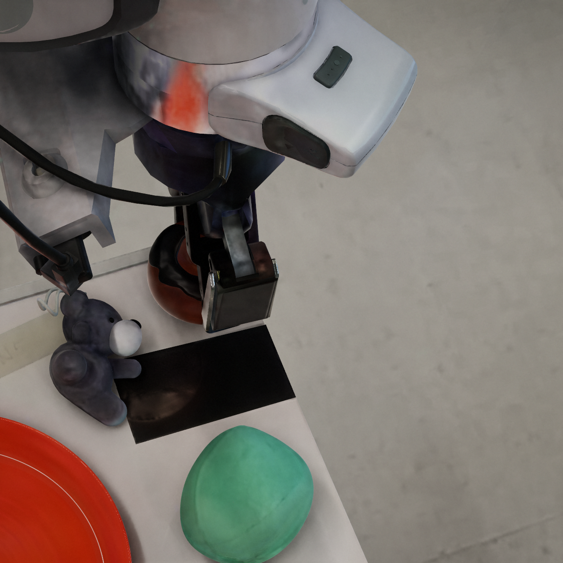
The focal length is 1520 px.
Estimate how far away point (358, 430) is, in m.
1.717
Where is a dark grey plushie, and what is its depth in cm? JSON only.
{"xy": [88, 374], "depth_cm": 78.1}
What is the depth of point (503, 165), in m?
1.928
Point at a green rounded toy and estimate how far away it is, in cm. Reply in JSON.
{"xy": [254, 528], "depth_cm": 71.4}
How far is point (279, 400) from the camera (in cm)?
80.7
